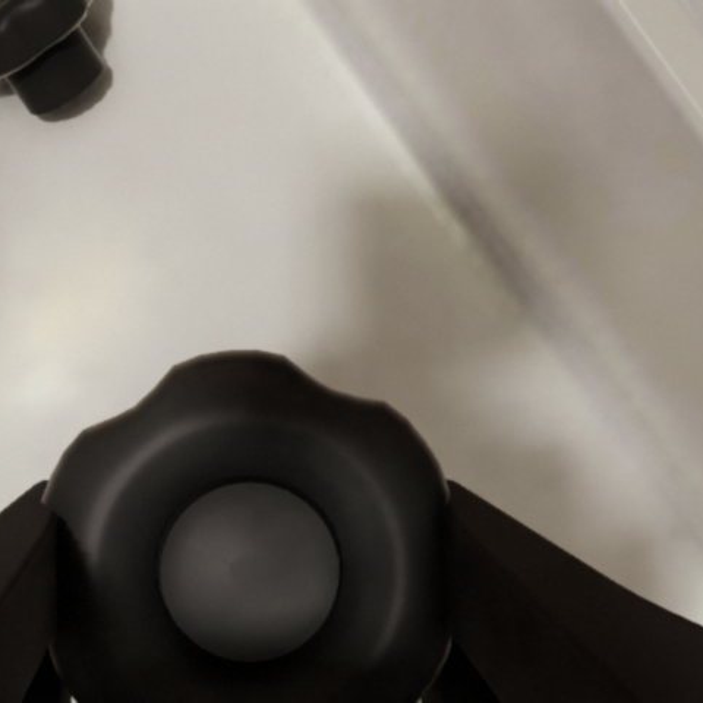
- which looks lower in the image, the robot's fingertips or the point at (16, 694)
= the point at (16, 694)
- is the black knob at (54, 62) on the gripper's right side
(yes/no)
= no
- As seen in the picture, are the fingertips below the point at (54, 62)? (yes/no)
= yes
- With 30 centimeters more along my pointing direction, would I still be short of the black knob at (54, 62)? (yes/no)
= no
